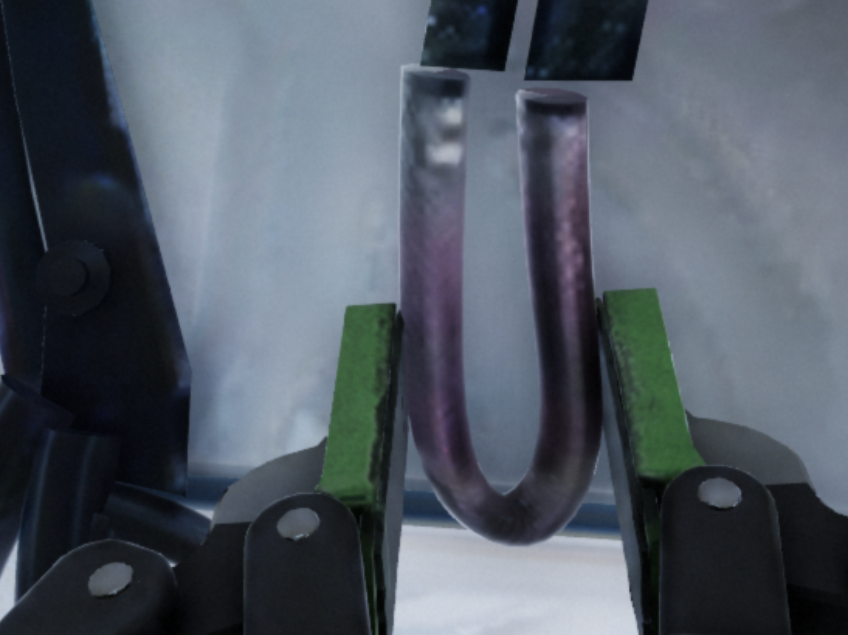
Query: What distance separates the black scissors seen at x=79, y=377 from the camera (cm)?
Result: roughly 17.2 cm
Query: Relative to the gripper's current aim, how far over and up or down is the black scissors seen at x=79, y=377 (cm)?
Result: left by 6.5 cm, then down by 0.8 cm
